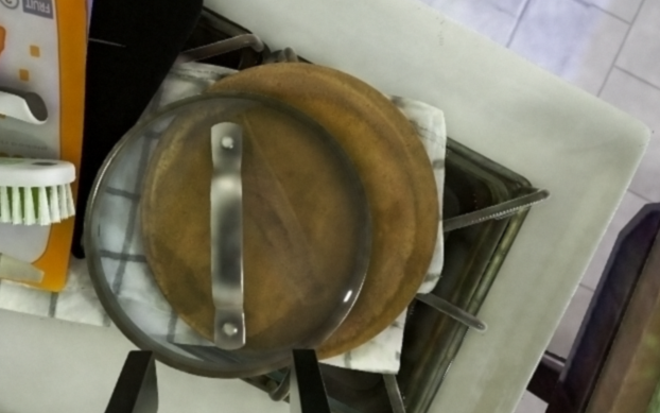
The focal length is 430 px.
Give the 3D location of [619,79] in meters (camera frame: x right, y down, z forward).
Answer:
(0.808, -0.371, 1.430)

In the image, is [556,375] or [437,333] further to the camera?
[556,375]

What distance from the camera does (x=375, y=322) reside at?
0.27 meters

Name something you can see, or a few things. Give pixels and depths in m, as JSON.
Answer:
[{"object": "glass lid", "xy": [276, 242], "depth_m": 0.239}, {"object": "stove burner grate", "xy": [528, 201], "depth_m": 0.309}]

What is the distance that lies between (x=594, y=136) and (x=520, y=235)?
3.38 inches

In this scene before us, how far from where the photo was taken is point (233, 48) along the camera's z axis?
0.26 metres

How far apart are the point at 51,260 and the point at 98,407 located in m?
0.12

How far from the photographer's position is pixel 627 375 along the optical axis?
0.58 metres

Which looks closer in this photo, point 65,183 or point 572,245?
point 65,183

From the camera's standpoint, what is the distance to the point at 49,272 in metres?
0.23

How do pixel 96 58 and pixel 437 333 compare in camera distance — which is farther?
pixel 437 333

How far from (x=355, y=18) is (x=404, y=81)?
0.185ft

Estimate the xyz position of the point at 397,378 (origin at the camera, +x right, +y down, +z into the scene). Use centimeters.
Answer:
(4.6, 12.9, 34.3)

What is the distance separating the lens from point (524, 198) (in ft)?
1.02

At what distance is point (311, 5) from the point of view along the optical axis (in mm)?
303

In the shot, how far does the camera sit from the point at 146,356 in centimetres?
11.7

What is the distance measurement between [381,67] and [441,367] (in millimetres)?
220

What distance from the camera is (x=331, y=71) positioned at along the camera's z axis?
259 mm
